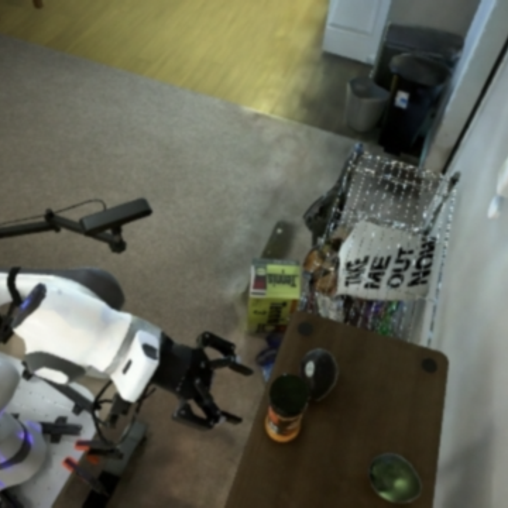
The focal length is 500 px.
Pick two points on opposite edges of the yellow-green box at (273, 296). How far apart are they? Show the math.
True span ~ 35.7 cm
Endpoints: (272, 330), (276, 259)
Span in pixels = sqrt((276 - 272)**2 + (330 - 259)**2) = 71 px
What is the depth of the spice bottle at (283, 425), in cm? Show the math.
True span ~ 5.4 cm
Endpoints: (265, 422), (300, 428)
Span in pixels = sqrt((300 - 265)**2 + (428 - 422)**2) = 36 px
Depth = focal length * true span / span in pixels = 500 * 5.4 / 36 = 75.0 cm
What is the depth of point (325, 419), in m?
0.812
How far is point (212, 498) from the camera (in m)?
2.003
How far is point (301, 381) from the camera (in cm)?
70.1
